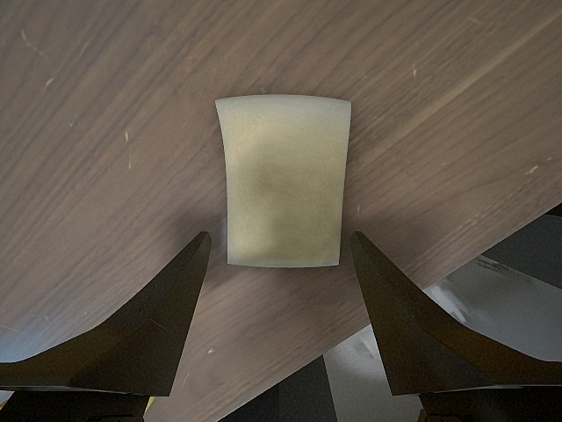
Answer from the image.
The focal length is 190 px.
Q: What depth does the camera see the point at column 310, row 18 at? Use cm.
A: 10.9 cm
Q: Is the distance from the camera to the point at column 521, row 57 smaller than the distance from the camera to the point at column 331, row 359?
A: Yes
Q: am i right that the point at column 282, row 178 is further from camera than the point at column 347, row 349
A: No
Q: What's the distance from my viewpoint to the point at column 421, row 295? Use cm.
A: 7.6 cm
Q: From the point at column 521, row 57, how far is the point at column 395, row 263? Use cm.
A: 14.6 cm
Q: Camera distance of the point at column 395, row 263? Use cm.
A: 14.2 cm
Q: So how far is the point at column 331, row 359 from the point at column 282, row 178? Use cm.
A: 155.1 cm
